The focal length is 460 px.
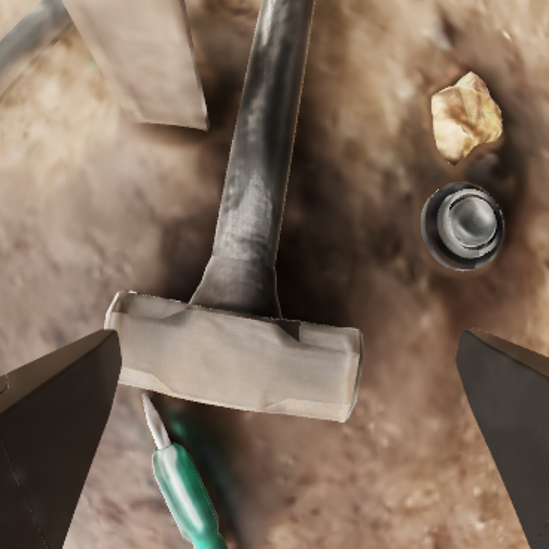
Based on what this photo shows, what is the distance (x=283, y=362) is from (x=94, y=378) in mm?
88

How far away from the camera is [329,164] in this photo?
8.33 inches

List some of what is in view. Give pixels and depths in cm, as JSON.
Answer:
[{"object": "hammer", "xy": [250, 331], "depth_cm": 16.8}, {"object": "green screwdriver", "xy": [180, 488], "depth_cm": 18.2}, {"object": "flat steel bar", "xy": [3, 78], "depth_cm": 20.6}]

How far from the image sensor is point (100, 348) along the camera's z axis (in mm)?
94

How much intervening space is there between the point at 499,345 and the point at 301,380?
0.285 feet

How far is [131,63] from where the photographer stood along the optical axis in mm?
150

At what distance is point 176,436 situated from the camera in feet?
0.638

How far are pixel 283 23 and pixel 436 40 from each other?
9.4 centimetres

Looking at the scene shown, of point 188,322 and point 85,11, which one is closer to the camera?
point 85,11

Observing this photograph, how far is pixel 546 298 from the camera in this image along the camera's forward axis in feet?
0.682

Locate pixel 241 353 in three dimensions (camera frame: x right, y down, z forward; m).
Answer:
(-0.012, 0.029, 0.167)

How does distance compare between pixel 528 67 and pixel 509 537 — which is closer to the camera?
pixel 509 537

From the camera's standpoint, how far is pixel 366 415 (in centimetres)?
20.3

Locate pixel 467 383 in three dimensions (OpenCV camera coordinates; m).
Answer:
(0.048, 0.027, 0.104)

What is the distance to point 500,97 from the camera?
0.735 ft

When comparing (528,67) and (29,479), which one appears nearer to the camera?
(29,479)

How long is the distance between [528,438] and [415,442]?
0.132 meters

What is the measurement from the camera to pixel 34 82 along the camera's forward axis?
0.214 m
